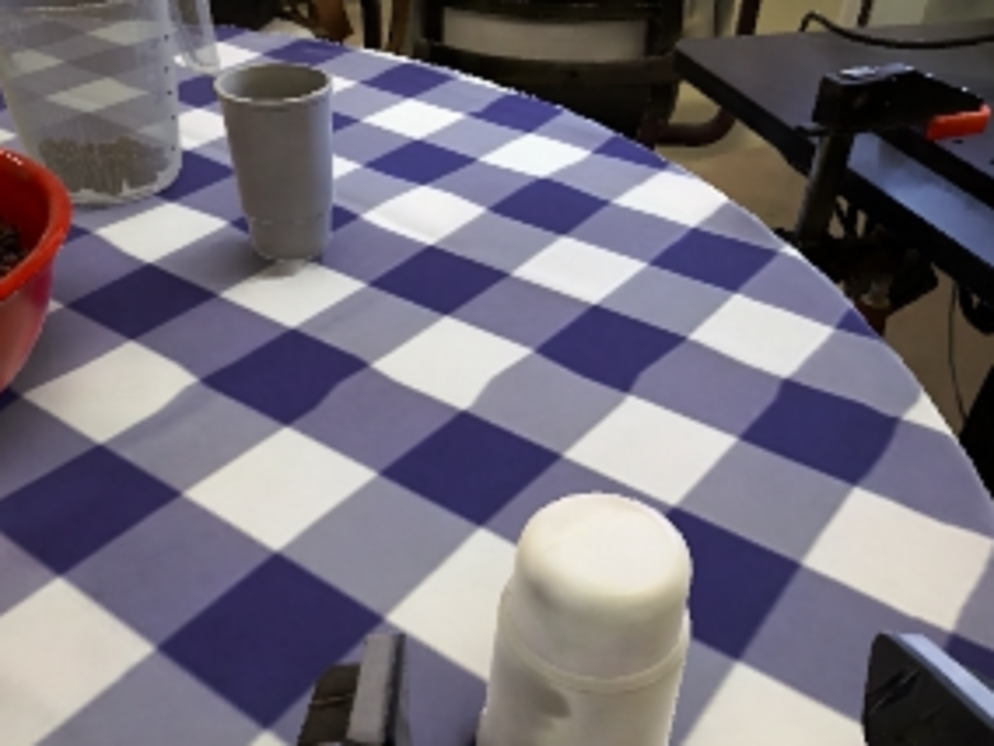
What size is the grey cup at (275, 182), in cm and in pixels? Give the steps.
True span: about 7.6 cm
Edge pixels: (272, 63), (278, 258)
Span in the image = sqrt((278 - 272)^2 + (258 - 63)^2) = 195 px
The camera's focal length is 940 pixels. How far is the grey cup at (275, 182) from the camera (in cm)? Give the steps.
Distance = focal length * true span / span in the image = 940 * 7.6 / 195 = 36.6 cm
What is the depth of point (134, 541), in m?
0.27
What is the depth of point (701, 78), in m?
0.58
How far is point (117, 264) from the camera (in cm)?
39.1
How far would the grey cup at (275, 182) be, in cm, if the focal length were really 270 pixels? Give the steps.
Distance = focal length * true span / span in the image = 270 * 7.6 / 195 = 10.5 cm
